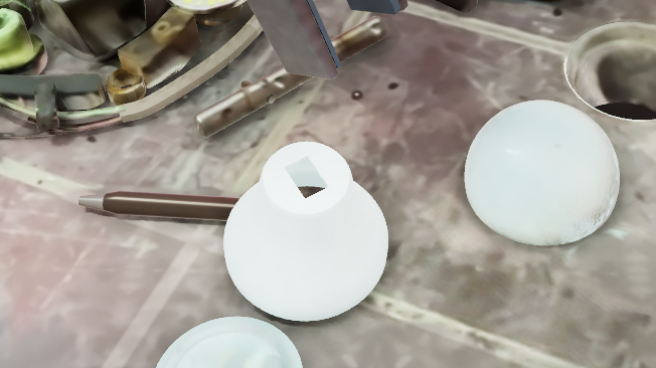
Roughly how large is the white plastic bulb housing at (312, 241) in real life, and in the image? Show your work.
Physical size ≈ 5.5 cm
Edges: (245, 192), (374, 286)
Apparent size = √((374 − 245)² + (286 − 192)²) = 160 px
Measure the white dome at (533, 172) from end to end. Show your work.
Physical size ≈ 5.6 cm
Edges: (464, 172), (619, 172)
Apparent size = 619 − 464 = 155 px
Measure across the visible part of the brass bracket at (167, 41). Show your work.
Physical size ≈ 2.1 cm
Edges: (154, 25), (185, 64)
Apparent size = √((185 − 154)² + (64 − 25)²) = 50 px
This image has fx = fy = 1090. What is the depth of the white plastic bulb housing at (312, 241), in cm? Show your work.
Depth = focal length × physical size / apparent size = 1090 × 5.5 / 160 = 37.5 cm
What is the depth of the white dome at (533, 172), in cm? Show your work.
Depth = focal length × physical size / apparent size = 1090 × 5.6 / 155 = 39.4 cm
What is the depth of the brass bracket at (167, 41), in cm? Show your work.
Depth = focal length × physical size / apparent size = 1090 × 2.1 / 50 = 45.8 cm
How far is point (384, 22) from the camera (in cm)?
46.6
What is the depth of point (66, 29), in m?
0.473
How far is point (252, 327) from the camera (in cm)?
37.2
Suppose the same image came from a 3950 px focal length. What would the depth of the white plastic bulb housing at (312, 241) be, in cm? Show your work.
Depth = focal length × physical size / apparent size = 3950 × 5.5 / 160 = 135.8 cm
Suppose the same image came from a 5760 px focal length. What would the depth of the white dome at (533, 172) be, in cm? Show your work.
Depth = focal length × physical size / apparent size = 5760 × 5.6 / 155 = 208.1 cm
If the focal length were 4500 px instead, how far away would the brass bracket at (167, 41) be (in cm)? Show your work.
Depth = focal length × physical size / apparent size = 4500 × 2.1 / 50 = 189.0 cm
